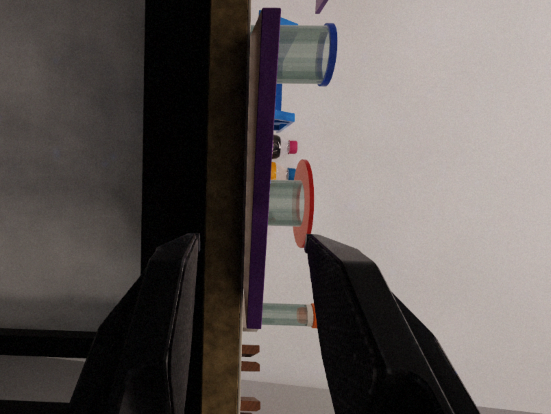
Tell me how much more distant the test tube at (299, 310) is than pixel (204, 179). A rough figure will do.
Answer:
approximately 25 cm
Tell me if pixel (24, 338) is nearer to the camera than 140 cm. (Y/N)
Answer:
Y
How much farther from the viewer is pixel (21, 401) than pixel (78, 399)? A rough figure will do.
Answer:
approximately 52 cm
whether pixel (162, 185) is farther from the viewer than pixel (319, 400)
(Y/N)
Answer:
N
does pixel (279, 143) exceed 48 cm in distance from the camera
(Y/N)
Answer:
Y
